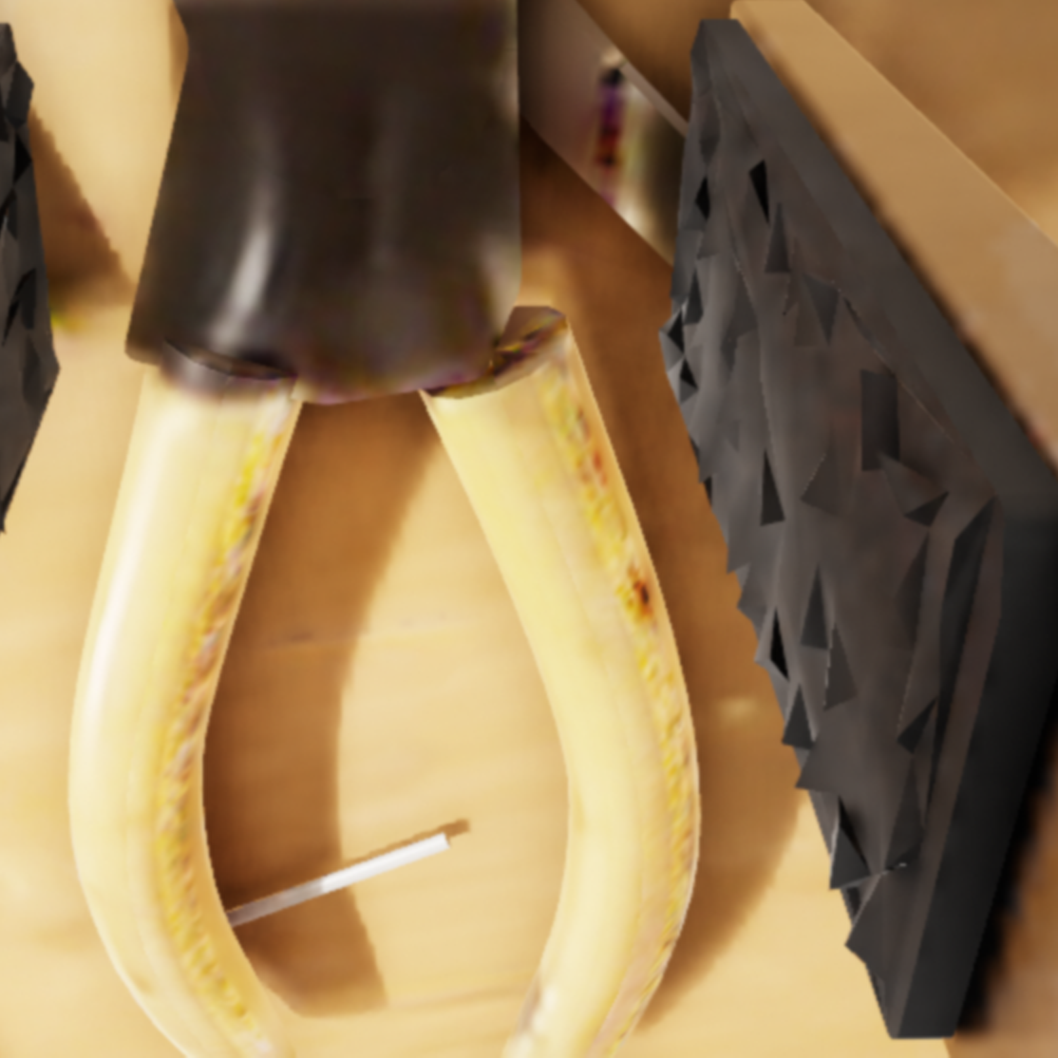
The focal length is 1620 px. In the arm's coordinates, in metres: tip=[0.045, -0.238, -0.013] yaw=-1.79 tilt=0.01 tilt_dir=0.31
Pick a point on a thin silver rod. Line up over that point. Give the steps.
Thin silver rod: at (275, 904)
Going straight down, the gripper lands at: (363, 156)
Error right in the picture ≈ -0.009 m
Error up in the picture ≈ -0.069 m
Picture right, in the arm's axes = (cos(yaw), sin(yaw)) = (cos(-1.79), sin(-1.79)) = (-0.217, -0.976)
Picture up, in the arm's axes = (-sin(yaw), cos(yaw)) = (0.976, -0.217)
Move = error right × picture right + error up × picture up = -0.009 × (-0.217, -0.976) + (-0.069) × (0.976, -0.217) = (-0.065, 0.024) m
Target = tip + move = (0.045, -0.238) + (-0.065, 0.024) = (-0.020, -0.214) m
Length of the move = √((-0.065)² + 0.024²) = 0.069 m
Lined up to begin with (within 0.02 m)? 0.069 ≥ 0.02, so no
